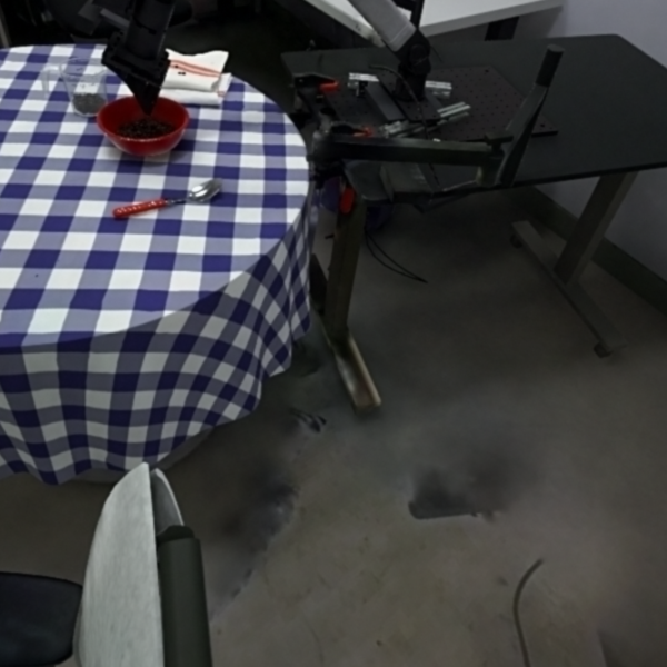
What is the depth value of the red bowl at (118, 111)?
110.6 cm
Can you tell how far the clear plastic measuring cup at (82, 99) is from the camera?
112.2 cm
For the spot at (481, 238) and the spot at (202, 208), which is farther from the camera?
The spot at (481, 238)
